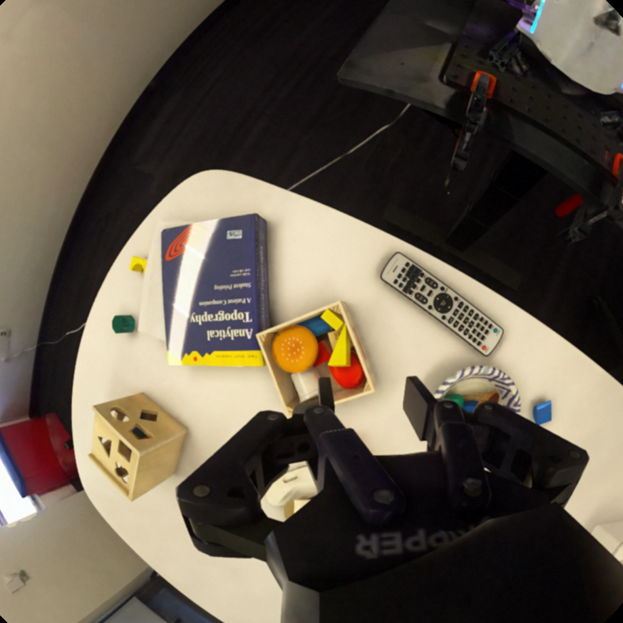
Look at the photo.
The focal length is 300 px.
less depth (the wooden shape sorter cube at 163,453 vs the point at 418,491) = point at 418,491
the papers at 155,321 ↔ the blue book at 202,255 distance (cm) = 15.2
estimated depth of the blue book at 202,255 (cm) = 45.9
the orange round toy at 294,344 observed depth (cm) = 41.7
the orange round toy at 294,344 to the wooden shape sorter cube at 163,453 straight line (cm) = 33.5
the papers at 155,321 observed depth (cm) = 48.4
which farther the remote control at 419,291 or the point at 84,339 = point at 84,339
